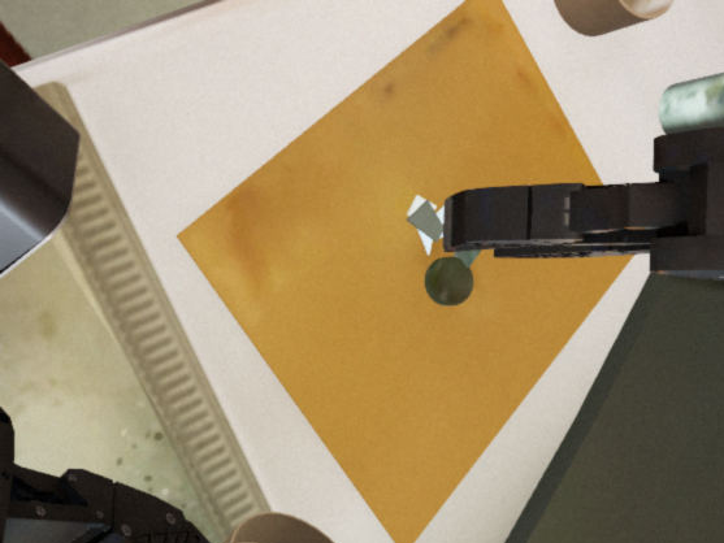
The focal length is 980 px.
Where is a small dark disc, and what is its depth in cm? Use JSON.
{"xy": [443, 273], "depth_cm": 51.4}
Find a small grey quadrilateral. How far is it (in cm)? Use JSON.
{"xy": [425, 213], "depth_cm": 51.1}
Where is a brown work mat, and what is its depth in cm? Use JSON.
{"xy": [317, 268], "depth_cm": 48.3}
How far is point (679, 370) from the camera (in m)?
0.60
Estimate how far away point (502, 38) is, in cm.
54.2
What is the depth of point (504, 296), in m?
0.55
